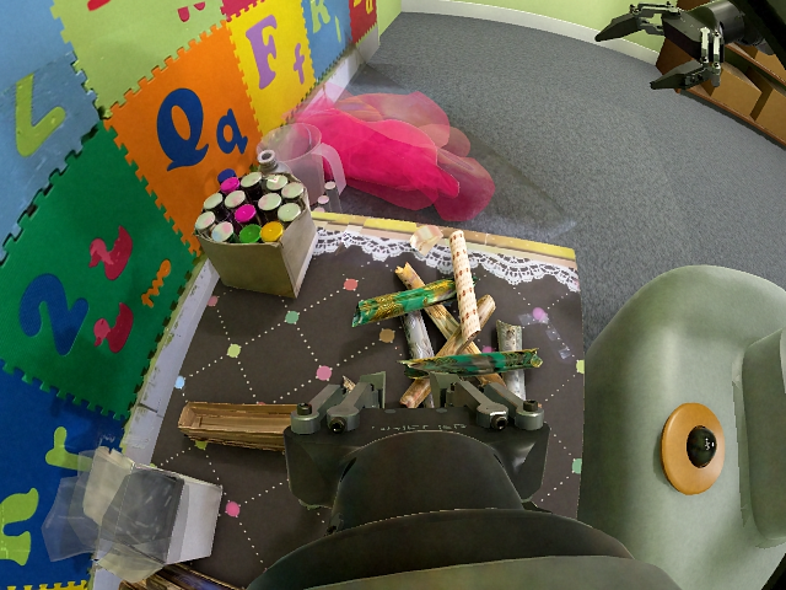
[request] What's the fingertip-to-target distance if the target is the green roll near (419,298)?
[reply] ~0.098 meters
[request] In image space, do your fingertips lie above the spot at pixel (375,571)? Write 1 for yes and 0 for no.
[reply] 1
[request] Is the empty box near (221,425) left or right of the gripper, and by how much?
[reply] 0.155 meters left
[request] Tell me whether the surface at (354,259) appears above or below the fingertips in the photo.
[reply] above
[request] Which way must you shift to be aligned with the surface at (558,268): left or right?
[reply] right
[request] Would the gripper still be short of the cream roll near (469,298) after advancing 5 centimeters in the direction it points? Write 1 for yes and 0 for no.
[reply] 1
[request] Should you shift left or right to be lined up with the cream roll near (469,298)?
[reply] right
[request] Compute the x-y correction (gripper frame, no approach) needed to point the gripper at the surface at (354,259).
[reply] 0.052 meters left / 0.084 meters up
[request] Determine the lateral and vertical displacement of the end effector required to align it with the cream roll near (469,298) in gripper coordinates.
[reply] 0.055 meters right / 0.047 meters up
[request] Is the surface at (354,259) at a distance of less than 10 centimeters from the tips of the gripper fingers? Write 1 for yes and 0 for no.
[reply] 0
